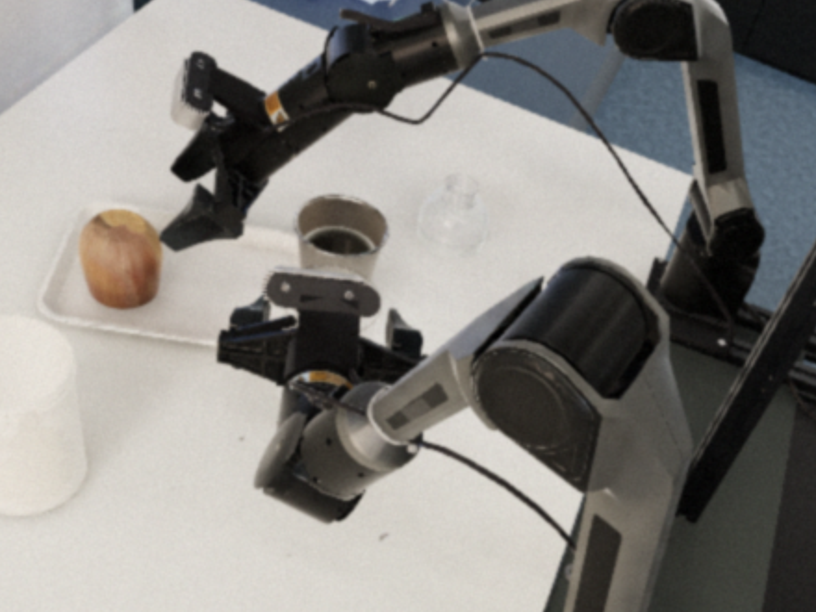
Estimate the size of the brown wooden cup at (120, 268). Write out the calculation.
Real span: about 9.6 cm
Edges: (120, 210), (120, 309)
Span in the image = 309 - 210 = 99 px
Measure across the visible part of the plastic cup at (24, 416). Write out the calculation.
Real span: about 16.3 cm
Edges: (24, 317), (24, 515)
Span in the image = 515 - 317 = 198 px
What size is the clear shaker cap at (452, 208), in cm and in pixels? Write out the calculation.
Real span: about 9.5 cm
Edges: (452, 174), (452, 259)
Span in the image = 259 - 174 = 85 px
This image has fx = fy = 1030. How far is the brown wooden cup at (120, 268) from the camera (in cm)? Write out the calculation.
Depth = focal length * real span / span in the image = 1030 * 9.6 / 99 = 99.9 cm
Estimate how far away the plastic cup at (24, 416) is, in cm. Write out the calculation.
Depth = focal length * real span / span in the image = 1030 * 16.3 / 198 = 84.8 cm
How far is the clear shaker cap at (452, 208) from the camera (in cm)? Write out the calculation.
Depth = focal length * real span / span in the image = 1030 * 9.5 / 85 = 115.1 cm
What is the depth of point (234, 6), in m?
1.40
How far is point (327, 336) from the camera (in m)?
0.75
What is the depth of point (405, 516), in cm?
94.0
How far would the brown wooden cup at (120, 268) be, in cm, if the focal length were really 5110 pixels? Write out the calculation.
Depth = focal length * real span / span in the image = 5110 * 9.6 / 99 = 495.5 cm
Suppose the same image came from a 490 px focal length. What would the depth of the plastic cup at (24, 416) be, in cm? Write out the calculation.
Depth = focal length * real span / span in the image = 490 * 16.3 / 198 = 40.3 cm
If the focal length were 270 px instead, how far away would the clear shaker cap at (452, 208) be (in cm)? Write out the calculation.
Depth = focal length * real span / span in the image = 270 * 9.5 / 85 = 30.2 cm
